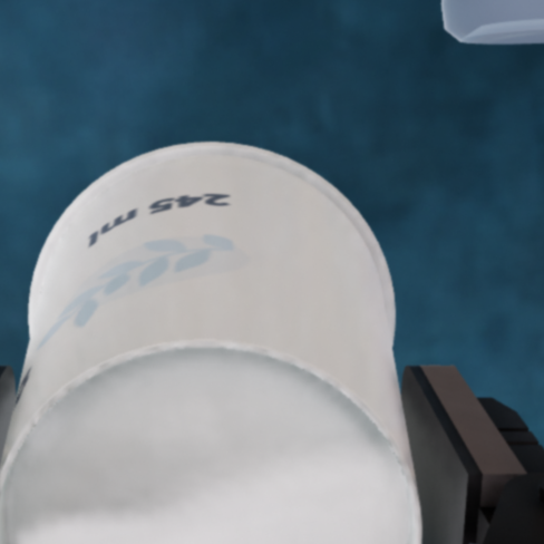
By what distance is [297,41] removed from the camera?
0.872ft

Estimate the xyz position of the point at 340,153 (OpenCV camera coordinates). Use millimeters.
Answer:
(19, -33, 275)

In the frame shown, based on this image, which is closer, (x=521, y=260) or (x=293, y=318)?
(x=293, y=318)

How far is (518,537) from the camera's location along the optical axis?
0.310 feet

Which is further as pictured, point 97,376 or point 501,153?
point 501,153

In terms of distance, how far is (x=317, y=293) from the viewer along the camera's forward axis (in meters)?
0.136

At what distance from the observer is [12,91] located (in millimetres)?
266

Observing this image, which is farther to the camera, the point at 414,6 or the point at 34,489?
the point at 414,6

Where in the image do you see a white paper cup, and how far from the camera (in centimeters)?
(249, 324), 11.7 centimeters

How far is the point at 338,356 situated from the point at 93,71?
16.9 cm

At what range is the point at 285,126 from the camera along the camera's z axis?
0.272 meters

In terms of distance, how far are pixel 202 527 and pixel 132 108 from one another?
0.552 ft

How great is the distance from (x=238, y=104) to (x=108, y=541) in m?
0.168

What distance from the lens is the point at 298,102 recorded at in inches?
10.65

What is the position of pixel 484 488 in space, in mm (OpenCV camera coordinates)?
(24, 24, 110)

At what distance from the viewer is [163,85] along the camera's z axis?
26.8 centimetres

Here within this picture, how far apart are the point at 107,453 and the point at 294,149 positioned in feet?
0.549

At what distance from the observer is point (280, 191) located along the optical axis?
17.6cm
